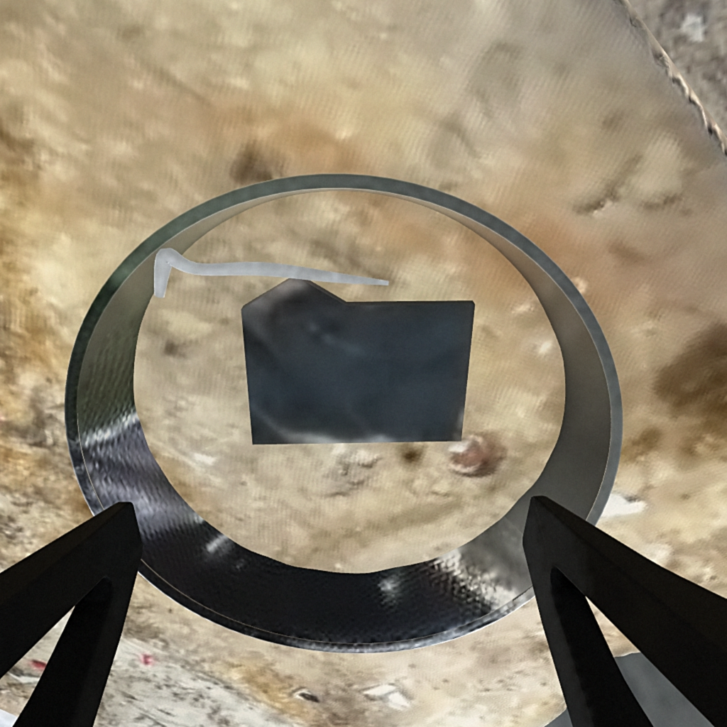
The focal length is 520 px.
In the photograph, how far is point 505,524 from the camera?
0.21 m

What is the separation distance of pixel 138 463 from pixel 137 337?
0.05 m

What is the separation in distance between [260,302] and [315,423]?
0.05 meters

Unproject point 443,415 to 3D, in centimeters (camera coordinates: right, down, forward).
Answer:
(2.7, 1.8, 17.3)

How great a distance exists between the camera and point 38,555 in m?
0.08

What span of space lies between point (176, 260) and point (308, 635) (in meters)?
0.15

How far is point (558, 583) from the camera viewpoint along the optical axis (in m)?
0.10

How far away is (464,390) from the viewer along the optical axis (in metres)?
0.17

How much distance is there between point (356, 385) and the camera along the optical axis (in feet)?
0.55

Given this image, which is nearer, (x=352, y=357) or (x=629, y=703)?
(x=629, y=703)

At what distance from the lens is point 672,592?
0.233 feet

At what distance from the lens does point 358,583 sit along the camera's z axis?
0.22m

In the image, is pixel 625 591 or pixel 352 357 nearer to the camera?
pixel 625 591

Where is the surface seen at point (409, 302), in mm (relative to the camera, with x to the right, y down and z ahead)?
(14, -19, 158)

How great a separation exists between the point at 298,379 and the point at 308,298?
2.8 centimetres

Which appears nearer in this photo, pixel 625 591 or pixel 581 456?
pixel 625 591

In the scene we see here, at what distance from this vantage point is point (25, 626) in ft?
0.24

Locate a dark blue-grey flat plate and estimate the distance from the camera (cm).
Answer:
(315, 393), 16.9 cm
